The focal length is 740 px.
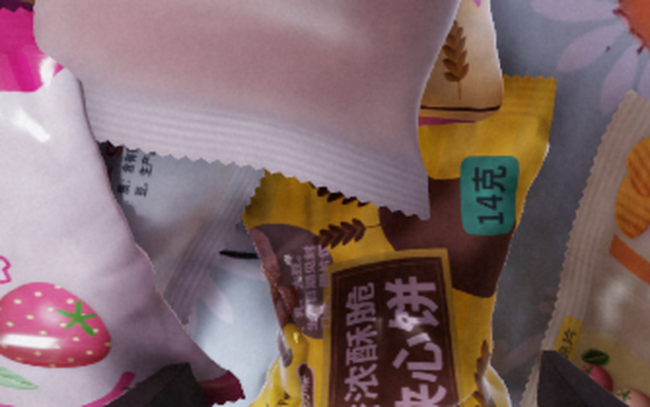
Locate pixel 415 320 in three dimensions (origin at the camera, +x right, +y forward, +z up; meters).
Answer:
(0.022, 0.181, -0.029)

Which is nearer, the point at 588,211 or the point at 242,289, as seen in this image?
the point at 588,211

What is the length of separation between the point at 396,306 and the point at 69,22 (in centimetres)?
9.7

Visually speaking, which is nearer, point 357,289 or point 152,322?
point 152,322

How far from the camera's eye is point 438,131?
18.6 cm

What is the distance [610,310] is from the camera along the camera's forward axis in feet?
0.59

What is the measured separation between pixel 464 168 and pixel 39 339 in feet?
0.34

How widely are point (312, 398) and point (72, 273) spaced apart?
0.242 ft

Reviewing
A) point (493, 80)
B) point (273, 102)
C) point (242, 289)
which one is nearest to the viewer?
point (273, 102)

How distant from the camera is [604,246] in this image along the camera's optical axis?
0.18 metres

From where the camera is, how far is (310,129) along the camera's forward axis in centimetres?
13.7

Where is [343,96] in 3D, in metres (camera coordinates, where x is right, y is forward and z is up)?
(0.003, 0.125, 0.018)

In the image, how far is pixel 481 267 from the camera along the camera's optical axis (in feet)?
0.59

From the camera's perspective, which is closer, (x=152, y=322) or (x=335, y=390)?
(x=152, y=322)

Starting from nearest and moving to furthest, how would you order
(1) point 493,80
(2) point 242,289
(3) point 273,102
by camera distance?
(3) point 273,102
(1) point 493,80
(2) point 242,289

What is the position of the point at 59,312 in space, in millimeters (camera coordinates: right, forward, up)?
(-50, 145, -21)

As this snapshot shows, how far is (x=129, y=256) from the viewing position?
0.500 ft

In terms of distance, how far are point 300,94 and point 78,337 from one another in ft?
0.21

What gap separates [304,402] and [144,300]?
6.3cm

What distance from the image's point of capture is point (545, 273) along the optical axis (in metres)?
0.22

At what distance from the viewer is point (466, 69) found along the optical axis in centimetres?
17.0

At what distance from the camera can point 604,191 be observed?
0.588 ft
